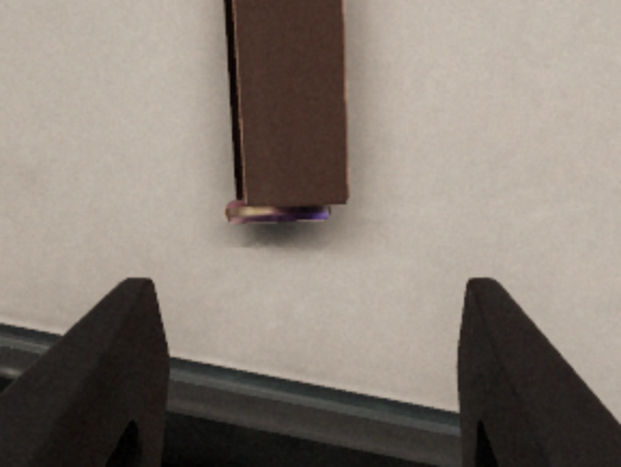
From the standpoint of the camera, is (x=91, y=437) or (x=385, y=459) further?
(x=385, y=459)

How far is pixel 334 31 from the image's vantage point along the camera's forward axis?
0.355 ft

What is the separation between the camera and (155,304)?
9.1 cm

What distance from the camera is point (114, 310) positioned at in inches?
3.17

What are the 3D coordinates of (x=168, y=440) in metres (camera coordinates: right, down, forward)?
(-0.128, 0.186, 0.758)

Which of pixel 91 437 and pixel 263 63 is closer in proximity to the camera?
pixel 91 437

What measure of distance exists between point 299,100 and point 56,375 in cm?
5.4

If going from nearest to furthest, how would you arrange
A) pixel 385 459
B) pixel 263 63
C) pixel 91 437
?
pixel 91 437 → pixel 263 63 → pixel 385 459

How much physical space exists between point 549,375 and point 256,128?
0.058m

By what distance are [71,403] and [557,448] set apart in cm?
3.6

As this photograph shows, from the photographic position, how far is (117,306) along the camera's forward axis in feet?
0.268

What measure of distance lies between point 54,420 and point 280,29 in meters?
0.063

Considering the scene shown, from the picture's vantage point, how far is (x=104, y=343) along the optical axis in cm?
7.4

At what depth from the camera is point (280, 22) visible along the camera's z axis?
0.355ft

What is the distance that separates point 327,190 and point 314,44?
1.9cm

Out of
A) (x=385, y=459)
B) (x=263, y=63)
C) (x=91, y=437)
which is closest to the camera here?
(x=91, y=437)

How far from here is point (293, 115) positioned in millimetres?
111

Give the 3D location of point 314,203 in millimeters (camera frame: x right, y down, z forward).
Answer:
(1, -4, 114)

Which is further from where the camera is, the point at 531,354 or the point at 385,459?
the point at 385,459

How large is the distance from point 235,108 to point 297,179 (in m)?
0.013

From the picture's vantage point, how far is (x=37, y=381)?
0.223 ft

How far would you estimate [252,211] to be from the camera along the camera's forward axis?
0.115 metres

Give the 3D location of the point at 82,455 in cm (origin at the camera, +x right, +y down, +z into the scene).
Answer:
(-1.8, 1.8, 6.7)
